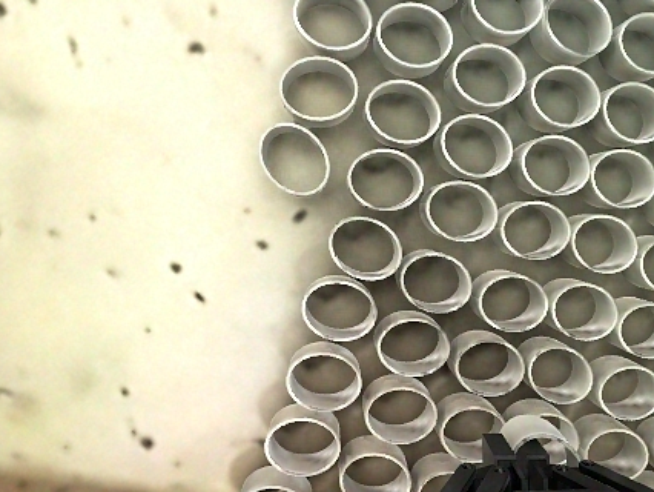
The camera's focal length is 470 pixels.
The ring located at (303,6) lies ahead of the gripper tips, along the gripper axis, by 2.7cm.
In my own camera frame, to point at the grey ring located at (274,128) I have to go up.
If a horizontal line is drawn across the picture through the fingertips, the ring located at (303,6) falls above it.
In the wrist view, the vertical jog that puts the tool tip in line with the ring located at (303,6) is 18.9cm up.
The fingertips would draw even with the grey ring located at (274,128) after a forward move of 1.9cm.
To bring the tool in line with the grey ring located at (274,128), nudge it left.
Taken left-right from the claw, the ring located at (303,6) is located 8.4cm left.
